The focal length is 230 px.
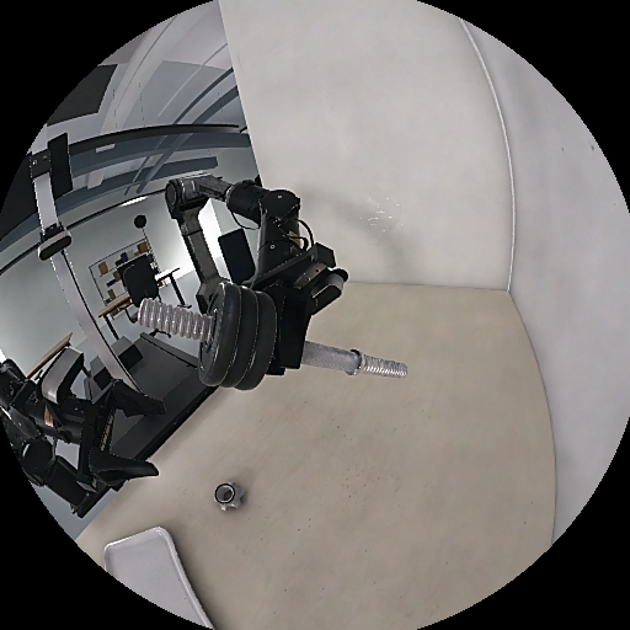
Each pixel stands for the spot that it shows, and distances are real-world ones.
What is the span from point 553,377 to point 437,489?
286mm

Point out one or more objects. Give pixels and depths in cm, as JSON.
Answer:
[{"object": "silver collar nut", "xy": [233, 487], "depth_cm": 26.2}, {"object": "black plate", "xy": [266, 331], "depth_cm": 16.8}, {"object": "silver dumbbell bar", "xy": [336, 358], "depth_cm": 24.6}]

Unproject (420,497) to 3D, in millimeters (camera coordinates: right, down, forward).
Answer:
(139, 242, 211)

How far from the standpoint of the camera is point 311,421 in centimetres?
37.6

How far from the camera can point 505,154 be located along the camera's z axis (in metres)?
0.357

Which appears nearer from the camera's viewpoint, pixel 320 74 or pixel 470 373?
pixel 470 373

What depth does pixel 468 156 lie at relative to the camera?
426mm

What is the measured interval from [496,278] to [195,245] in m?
0.859

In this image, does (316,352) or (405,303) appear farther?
(405,303)

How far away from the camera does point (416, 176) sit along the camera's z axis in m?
0.542

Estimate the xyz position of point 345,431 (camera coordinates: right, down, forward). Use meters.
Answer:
(0.050, 0.193, 0.343)

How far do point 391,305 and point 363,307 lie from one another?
8.8cm

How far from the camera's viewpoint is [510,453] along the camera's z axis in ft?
0.671

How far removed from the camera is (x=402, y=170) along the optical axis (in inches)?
21.74

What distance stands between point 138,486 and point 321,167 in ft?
3.325

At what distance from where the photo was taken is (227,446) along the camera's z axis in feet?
1.161

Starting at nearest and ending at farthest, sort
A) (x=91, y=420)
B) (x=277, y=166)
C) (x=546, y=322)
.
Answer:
1. (x=91, y=420)
2. (x=546, y=322)
3. (x=277, y=166)

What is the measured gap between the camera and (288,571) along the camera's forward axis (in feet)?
0.497
